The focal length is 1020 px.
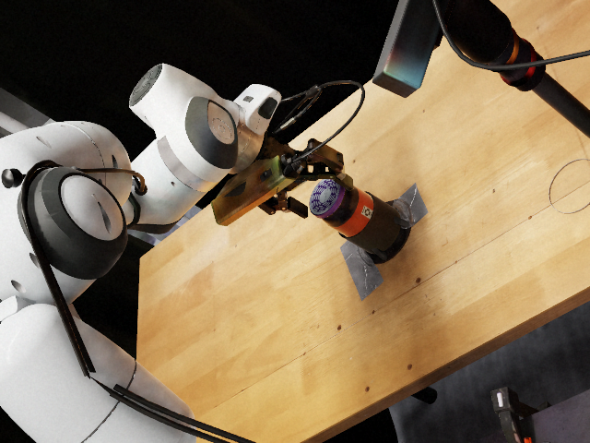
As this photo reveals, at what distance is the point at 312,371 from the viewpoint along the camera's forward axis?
157.2cm

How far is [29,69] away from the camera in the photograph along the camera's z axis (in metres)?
1.947

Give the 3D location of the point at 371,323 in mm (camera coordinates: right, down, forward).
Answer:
(114, 151, 1519)

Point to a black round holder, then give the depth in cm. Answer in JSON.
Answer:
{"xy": [373, 246], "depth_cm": 154.3}

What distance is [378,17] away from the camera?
6.920 feet

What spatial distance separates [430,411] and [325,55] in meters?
0.978

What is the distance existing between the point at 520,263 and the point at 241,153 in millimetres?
399

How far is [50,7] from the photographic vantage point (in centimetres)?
189.4

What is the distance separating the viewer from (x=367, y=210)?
4.945 feet

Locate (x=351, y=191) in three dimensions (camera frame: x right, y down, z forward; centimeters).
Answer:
(8.3, -4.4, 149.8)

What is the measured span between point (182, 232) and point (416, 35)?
3.938ft

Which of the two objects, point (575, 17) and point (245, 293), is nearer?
point (575, 17)

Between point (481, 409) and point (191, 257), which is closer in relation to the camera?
point (191, 257)

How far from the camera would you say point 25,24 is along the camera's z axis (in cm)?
189.1

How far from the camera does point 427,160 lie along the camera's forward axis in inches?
62.20

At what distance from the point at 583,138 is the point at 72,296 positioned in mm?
753

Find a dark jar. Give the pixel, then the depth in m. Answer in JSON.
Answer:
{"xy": [348, 213], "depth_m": 1.492}

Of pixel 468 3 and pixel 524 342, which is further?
pixel 524 342

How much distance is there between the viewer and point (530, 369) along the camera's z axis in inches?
92.77
